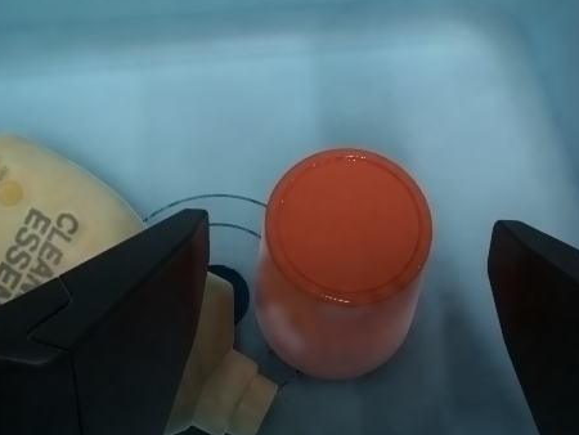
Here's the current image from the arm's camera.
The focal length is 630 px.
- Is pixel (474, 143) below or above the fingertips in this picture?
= Above
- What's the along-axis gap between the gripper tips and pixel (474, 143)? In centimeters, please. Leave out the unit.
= 7.3
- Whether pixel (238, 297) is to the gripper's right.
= No
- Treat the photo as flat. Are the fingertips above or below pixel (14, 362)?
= Above
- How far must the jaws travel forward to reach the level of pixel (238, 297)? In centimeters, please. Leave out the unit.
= 4.2
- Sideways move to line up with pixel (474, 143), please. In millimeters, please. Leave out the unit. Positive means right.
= 40
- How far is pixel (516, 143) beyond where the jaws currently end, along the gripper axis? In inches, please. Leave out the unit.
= 2.9
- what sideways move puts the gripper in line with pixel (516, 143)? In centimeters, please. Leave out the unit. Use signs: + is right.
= 5.2
